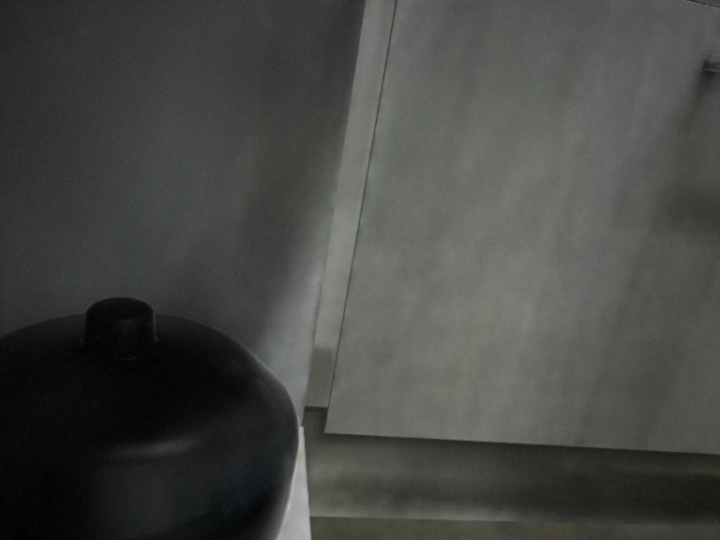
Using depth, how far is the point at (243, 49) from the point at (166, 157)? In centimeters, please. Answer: 8.6 cm
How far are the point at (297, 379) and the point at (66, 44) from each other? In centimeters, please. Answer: 27.4 cm
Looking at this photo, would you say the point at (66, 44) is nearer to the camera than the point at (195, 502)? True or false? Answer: false
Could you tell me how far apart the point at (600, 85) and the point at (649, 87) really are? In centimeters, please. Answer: 4.0 cm
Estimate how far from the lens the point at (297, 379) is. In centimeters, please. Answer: 43.0 cm
